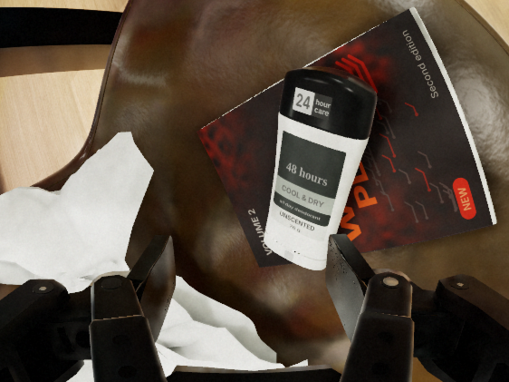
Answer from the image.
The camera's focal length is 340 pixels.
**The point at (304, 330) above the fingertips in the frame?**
no

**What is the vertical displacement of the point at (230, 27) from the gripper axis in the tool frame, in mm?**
up by 124

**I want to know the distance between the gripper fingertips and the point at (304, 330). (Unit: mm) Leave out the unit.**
231

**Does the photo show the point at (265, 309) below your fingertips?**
yes

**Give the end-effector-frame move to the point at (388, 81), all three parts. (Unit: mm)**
right by 87; up by 76; forward by 79

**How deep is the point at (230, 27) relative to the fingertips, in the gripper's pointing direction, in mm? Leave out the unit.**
158

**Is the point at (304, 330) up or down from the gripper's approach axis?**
down

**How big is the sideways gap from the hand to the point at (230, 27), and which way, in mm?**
left by 16

